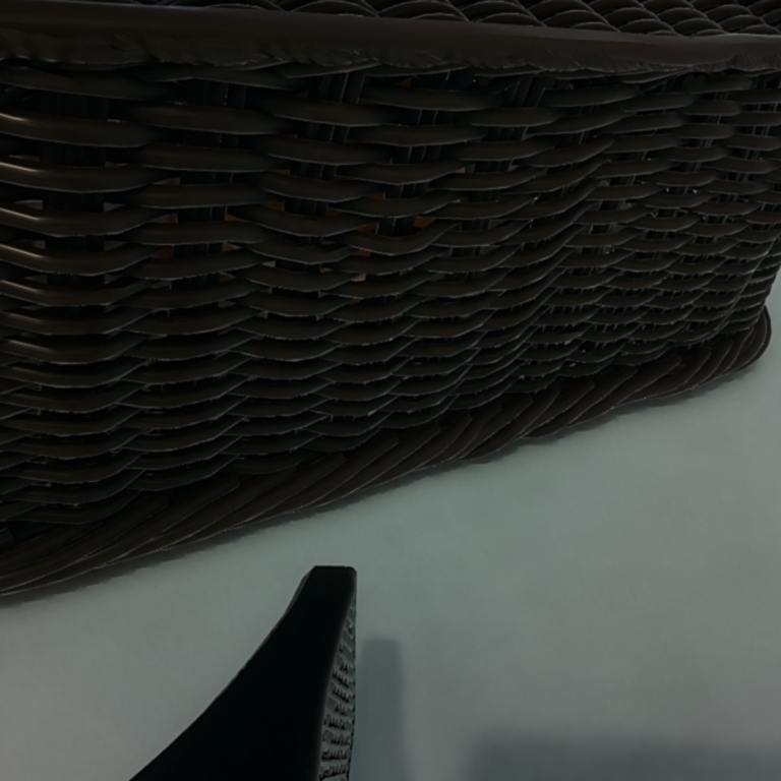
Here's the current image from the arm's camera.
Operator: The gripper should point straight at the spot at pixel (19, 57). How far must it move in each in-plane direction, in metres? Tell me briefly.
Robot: Approximately 0.089 metres to the left and 0.080 metres up.
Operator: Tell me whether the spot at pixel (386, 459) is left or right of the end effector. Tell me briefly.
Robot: Left!
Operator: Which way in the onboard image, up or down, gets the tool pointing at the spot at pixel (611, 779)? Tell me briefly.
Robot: Down, toward the spot at pixel (611, 779).
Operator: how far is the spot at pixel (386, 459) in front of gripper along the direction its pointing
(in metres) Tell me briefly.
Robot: Looks like 0.070 metres.
